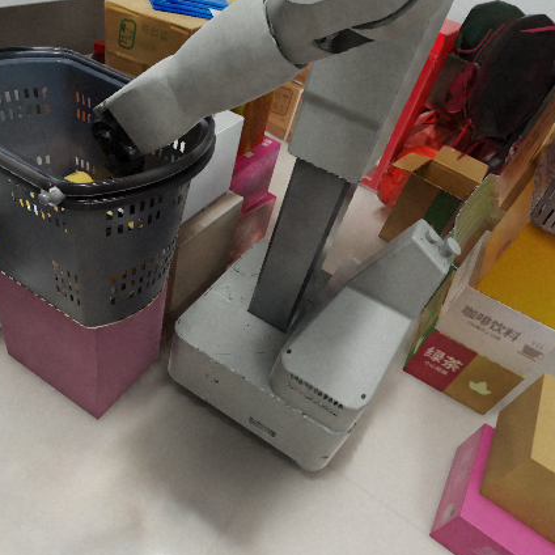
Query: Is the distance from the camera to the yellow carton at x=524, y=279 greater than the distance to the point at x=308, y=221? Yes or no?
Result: yes
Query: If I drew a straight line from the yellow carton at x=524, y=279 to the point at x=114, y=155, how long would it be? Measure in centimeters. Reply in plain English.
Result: Between the yellow carton at x=524, y=279 and the point at x=114, y=155, the distance is 103.4 centimeters.
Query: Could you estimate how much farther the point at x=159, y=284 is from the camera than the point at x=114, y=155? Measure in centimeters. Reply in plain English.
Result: Measured from the camera, the point at x=159, y=284 sits behind the point at x=114, y=155 by 26.1 centimeters.
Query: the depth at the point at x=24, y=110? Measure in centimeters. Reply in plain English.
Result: The point at x=24, y=110 appears at a camera distance of 90.7 centimeters.
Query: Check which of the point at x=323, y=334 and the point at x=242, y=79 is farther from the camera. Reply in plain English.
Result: For the point at x=323, y=334 versus the point at x=242, y=79, the deeper object is the point at x=323, y=334.
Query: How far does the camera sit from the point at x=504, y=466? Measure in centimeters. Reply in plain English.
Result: The distance from the camera to the point at x=504, y=466 is 108.6 centimeters.
